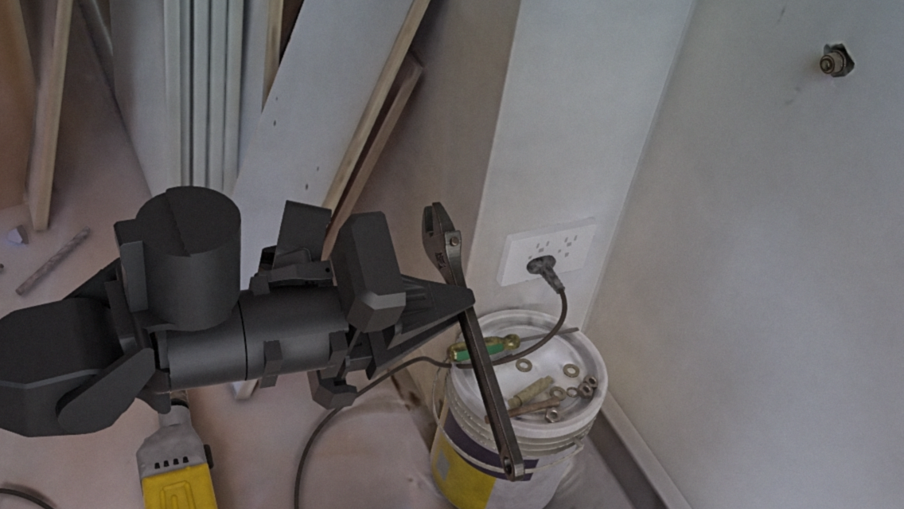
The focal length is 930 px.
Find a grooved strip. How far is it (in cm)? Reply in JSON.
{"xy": [201, 25], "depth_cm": 126.3}
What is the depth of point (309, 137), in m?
1.104
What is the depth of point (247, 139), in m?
1.360
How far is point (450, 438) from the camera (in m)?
1.060
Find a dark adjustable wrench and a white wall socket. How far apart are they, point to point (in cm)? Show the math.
Dark adjustable wrench: at (479, 367), depth ≈ 60.8 cm
White wall socket: at (520, 252), depth ≈ 105.0 cm
Gap across the image ≈ 12.1 cm
Depth gap = 105.0 − 60.8 = 44.2 cm
Total distance = √(gap across the image² + depth gap²) = √(12.1² + 44.2²) = 45.8 cm
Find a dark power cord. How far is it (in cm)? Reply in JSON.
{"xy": [535, 268], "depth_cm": 106.6}
